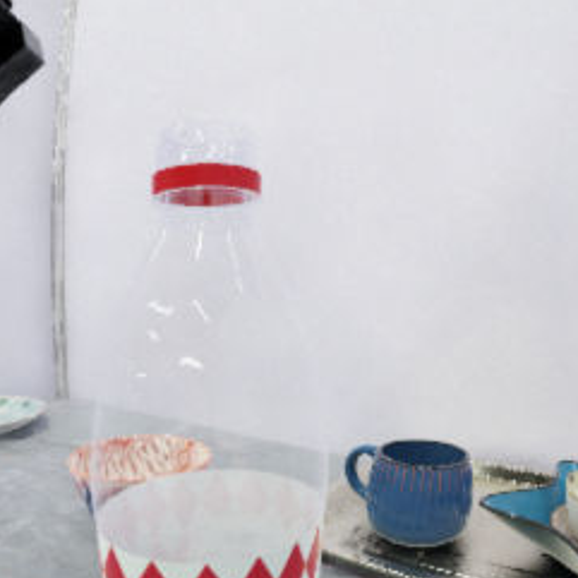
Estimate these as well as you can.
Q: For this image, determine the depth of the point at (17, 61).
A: 16.9cm
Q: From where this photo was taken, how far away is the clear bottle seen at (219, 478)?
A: 9.6cm
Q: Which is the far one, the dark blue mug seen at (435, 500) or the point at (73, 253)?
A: The point at (73, 253)
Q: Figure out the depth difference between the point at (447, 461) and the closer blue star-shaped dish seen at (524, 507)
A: 5.1cm
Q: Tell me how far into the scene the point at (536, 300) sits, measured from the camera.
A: 47.1cm
